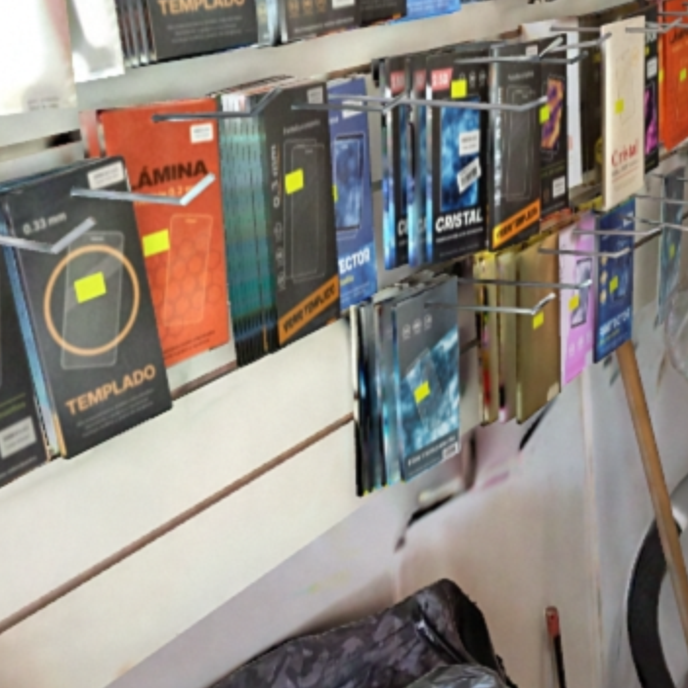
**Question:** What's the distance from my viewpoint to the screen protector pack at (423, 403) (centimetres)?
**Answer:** ~103.9 centimeters

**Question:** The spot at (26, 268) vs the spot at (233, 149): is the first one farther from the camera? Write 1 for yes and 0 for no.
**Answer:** 0

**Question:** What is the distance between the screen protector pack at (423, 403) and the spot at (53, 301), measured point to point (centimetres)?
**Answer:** ~41.5 centimeters

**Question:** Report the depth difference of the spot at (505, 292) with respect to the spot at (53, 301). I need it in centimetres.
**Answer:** ~41.2 centimeters

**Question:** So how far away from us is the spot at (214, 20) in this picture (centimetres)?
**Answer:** ~78.3 centimeters

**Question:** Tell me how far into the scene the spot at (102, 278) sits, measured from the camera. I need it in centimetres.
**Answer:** ~73.9 centimeters

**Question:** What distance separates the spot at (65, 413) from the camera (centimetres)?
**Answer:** ~73.7 centimeters

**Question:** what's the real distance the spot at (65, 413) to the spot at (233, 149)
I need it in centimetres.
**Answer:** ~21.7 centimeters

